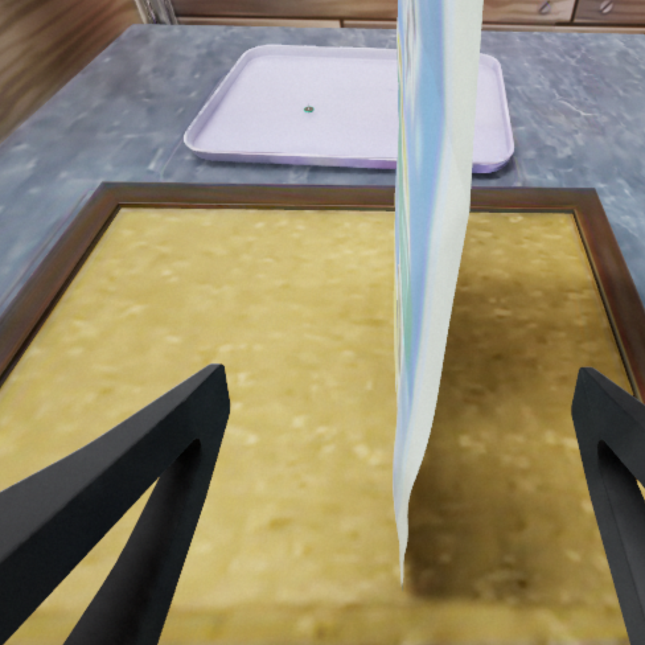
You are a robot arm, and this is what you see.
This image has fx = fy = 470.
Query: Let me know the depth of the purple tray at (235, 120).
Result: Estimated at 18.2 inches.
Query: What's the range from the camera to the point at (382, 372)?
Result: Maybe 11.4 inches.
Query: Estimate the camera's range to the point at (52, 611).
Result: Roughly 10.3 inches from the viewpoint.
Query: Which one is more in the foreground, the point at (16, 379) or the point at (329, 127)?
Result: The point at (16, 379).
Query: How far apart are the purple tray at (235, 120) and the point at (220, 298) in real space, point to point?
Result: About 8.9 inches apart.
